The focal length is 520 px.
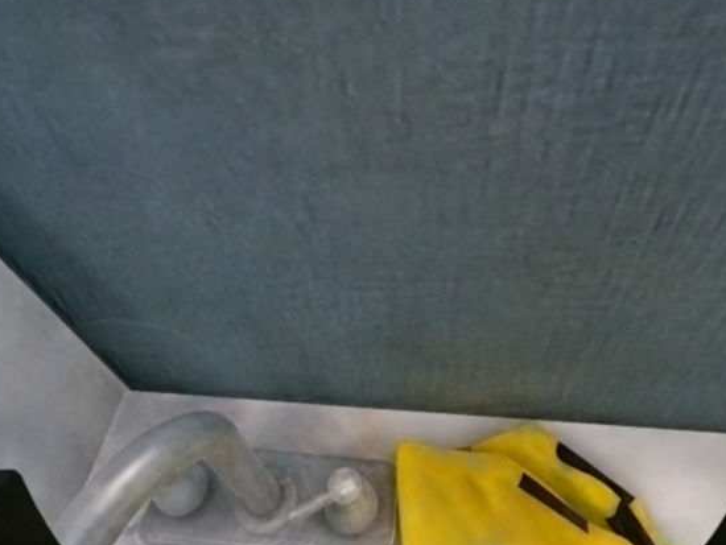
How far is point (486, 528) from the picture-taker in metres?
0.268

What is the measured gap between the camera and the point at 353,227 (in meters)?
0.206

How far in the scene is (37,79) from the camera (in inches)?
6.49

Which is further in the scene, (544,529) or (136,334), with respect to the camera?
(136,334)

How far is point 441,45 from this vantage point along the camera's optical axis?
141 millimetres

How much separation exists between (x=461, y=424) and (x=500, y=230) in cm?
18.0

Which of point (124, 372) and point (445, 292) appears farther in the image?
point (124, 372)

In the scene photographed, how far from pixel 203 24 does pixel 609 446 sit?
0.319 m

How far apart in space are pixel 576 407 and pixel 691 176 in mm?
187

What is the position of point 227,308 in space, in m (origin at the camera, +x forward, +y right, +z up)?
(0.267, -0.070, -0.018)

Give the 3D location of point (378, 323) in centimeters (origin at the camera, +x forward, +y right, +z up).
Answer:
(26.3, 0.8, -2.6)

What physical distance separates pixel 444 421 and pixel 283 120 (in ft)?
0.781

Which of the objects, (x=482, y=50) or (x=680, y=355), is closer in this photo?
(x=482, y=50)

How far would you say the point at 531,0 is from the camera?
12.9cm

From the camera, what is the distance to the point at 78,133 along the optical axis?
182 millimetres

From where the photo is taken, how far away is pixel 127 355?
32.7 centimetres

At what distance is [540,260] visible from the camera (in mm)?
210
